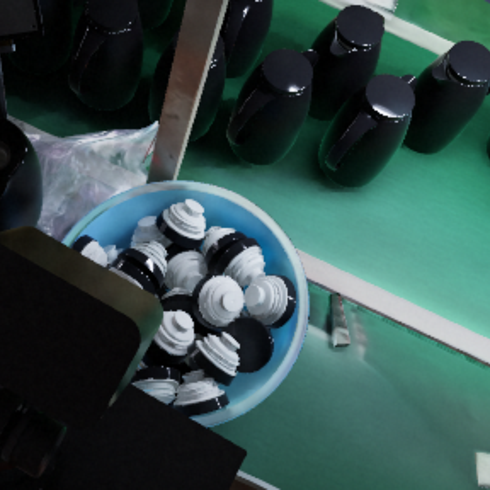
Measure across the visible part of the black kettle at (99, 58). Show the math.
Physical size ≈ 11.5 cm
Opposite edges: (71, 55), (142, 64)
Size in pixels = √((142 - 71)² + (64 - 55)²) = 72 px
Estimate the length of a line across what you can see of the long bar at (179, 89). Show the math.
Physical size ≈ 4.5 cm
Opposite edges: (166, 86), (200, 95)
Size in pixels = √((200 - 166)² + (95 - 86)²) = 35 px
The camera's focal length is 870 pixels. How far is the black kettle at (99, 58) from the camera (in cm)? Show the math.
Distance = focal length × physical size / size in pixels = 870 × 11.5 / 72 = 139.0 cm
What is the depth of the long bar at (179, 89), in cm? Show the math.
Distance = focal length × physical size / size in pixels = 870 × 4.5 / 35 = 111.9 cm
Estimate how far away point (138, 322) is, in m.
0.459
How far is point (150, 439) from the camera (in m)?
0.629
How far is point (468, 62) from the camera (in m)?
1.366
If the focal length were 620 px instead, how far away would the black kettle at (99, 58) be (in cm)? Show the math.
Distance = focal length × physical size / size in pixels = 620 × 11.5 / 72 = 99.0 cm
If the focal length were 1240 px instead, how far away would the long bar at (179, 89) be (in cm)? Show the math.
Distance = focal length × physical size / size in pixels = 1240 × 4.5 / 35 = 159.4 cm
